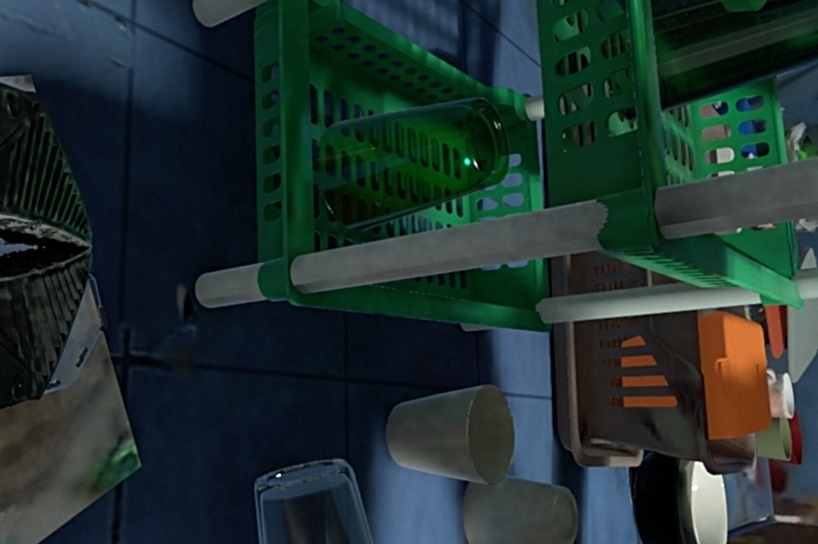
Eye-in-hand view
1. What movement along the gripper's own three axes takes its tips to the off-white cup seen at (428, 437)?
0.095 meters right, 0.141 meters down and 0.391 meters forward, gripper frame.
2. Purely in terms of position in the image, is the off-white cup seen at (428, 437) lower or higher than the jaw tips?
In the image, the off-white cup seen at (428, 437) appears lower than the jaw tips.
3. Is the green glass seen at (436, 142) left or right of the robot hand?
Going by the photo, right.
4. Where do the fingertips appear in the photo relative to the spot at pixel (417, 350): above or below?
In the photo, the fingertips are above the spot at pixel (417, 350).
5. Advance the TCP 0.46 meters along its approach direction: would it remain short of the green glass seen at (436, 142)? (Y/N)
N
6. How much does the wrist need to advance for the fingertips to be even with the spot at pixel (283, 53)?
About 0.261 meters, forward only.
